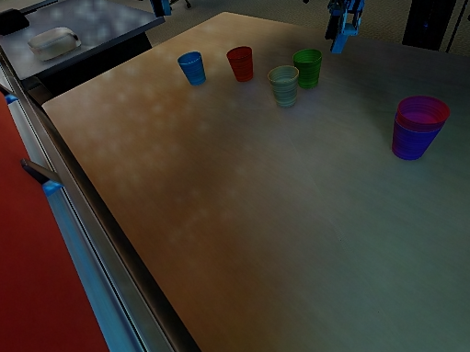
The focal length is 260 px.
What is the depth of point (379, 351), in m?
0.317
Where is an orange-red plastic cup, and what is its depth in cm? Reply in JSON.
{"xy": [236, 55], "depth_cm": 79.6}
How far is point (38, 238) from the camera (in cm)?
34.6
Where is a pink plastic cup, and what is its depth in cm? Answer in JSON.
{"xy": [435, 114], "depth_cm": 45.7}
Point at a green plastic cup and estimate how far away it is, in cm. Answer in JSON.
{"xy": [313, 62], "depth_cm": 64.8}
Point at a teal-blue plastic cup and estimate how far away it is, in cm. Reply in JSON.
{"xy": [194, 77], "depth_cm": 81.4}
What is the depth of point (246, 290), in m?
0.392
